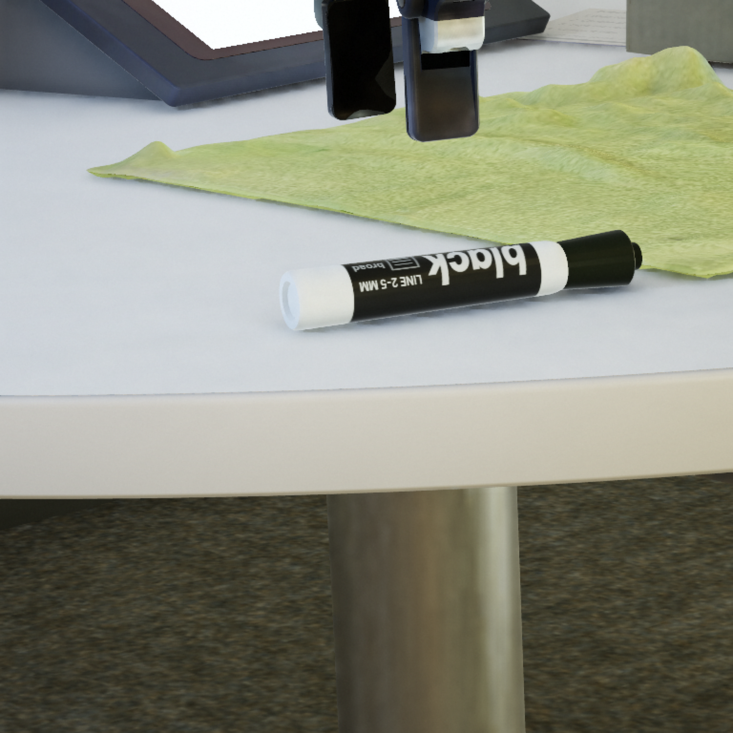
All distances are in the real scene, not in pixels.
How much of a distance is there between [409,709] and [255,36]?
361 mm

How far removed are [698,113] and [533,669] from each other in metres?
1.505

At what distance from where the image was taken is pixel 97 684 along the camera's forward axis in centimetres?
269.1

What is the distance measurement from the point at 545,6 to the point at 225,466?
1001 mm

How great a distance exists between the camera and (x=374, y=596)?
1.459 metres

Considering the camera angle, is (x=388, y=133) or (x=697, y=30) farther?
(x=697, y=30)

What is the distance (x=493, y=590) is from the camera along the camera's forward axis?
4.806 ft

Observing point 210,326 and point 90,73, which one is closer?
point 210,326

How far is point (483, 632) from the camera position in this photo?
57.66 inches

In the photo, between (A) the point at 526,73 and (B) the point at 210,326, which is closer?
(B) the point at 210,326

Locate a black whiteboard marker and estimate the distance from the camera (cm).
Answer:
[325, 304], 84.5 cm

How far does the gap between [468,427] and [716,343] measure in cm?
8.4

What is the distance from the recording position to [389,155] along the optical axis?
1.143 metres

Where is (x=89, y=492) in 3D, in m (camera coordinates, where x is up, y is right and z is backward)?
(-0.035, -0.078, -0.785)

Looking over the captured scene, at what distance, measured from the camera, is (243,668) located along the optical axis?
271.7 cm

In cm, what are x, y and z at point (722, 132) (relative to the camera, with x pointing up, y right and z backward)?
(9.8, 14.9, -116.2)

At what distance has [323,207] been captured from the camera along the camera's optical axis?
1.046 metres

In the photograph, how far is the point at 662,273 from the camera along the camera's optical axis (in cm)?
91.0
